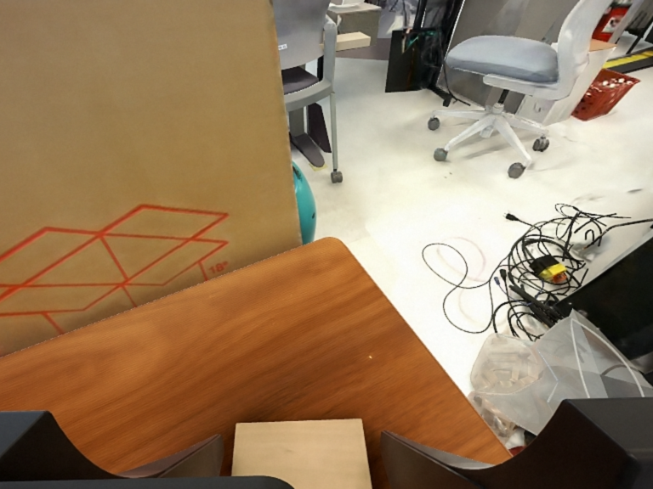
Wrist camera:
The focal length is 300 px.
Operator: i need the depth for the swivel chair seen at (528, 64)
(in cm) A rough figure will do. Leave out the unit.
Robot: 137
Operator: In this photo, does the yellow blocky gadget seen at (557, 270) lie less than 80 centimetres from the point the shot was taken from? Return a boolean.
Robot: False
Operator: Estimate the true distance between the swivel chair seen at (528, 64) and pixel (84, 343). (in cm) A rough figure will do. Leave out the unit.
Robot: 176
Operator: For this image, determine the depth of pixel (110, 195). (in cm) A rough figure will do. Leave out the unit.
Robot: 16
